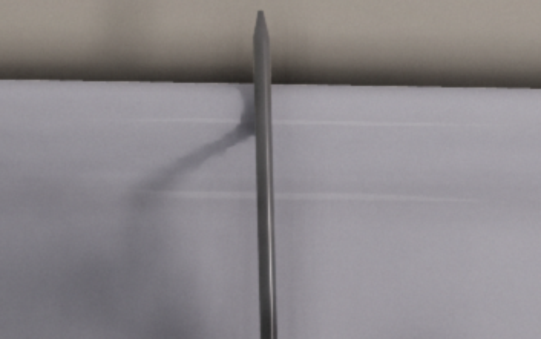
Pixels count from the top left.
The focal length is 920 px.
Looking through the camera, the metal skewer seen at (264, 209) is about thirteen centimetres away.
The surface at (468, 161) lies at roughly fourteen centimetres from the camera.
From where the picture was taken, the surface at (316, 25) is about sixteen centimetres away.
